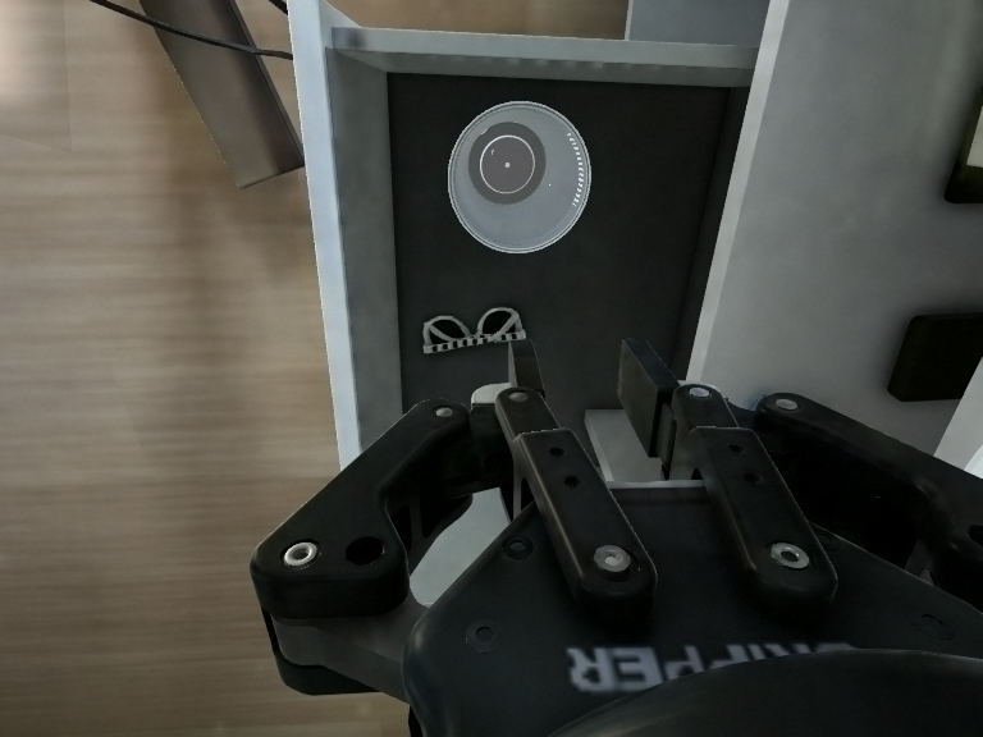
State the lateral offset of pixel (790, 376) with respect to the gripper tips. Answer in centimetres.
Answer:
right by 17.9
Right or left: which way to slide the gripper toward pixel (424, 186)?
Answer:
left
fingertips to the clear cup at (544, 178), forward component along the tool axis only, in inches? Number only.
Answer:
16.6
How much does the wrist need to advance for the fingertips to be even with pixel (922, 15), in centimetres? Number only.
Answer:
15.9
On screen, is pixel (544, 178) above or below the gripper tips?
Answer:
above
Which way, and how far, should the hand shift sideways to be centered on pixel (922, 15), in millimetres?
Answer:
right by 194
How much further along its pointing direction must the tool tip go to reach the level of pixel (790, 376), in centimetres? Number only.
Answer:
16.0
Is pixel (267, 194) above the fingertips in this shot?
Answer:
yes
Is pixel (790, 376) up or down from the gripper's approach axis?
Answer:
down
